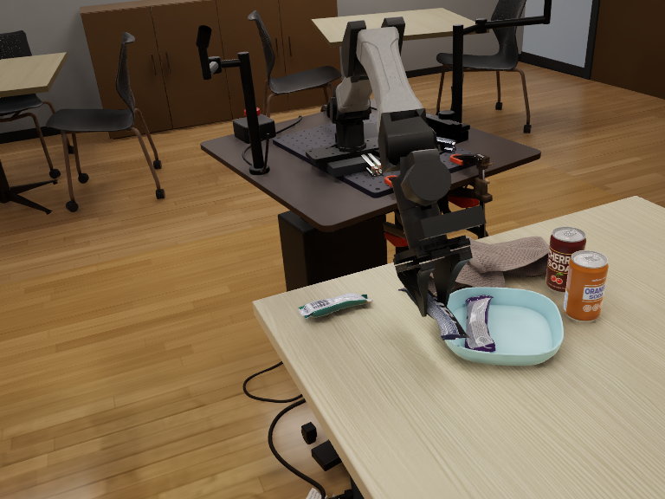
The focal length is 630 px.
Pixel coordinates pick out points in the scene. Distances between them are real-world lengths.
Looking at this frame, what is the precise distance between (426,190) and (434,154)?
49mm

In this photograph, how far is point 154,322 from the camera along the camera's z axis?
2.403m

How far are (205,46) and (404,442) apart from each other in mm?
776

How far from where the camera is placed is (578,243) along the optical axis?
104.8 cm

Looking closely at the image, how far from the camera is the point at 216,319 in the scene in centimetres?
239.3

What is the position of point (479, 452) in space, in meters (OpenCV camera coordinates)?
(0.184, 0.254, 0.793)

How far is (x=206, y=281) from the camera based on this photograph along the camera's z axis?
2658mm

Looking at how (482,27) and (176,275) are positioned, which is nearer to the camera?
(482,27)

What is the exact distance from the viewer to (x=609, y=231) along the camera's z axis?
4.222 ft

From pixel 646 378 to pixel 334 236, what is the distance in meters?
1.088

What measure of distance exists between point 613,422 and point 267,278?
75.84 inches

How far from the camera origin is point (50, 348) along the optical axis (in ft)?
7.543

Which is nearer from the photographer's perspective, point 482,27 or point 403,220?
point 403,220

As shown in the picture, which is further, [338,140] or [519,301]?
[338,140]

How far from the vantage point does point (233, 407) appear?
1.945 metres

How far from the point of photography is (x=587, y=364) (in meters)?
0.929

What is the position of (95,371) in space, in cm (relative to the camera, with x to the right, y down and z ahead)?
(-80.7, 41.5, 216.0)
